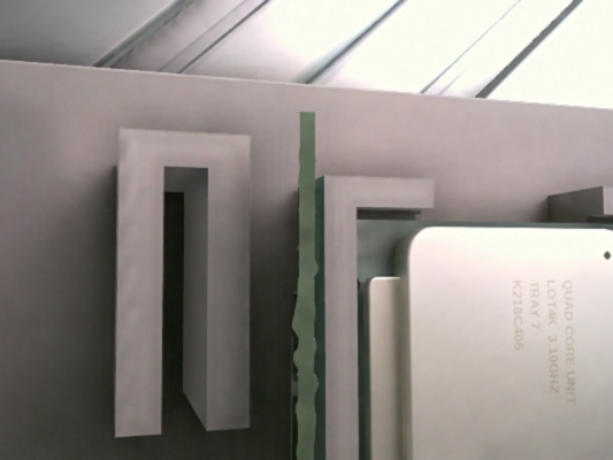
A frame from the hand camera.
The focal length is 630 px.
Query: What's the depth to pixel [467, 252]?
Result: Approximately 9.3 cm
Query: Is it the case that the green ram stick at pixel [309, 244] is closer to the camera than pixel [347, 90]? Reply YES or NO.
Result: YES
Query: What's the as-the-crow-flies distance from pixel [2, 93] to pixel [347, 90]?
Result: Approximately 5.4 cm
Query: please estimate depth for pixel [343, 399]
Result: Approximately 8.9 cm
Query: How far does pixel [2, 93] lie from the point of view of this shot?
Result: Approximately 9.0 cm
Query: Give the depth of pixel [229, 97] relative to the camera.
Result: Approximately 10.0 cm
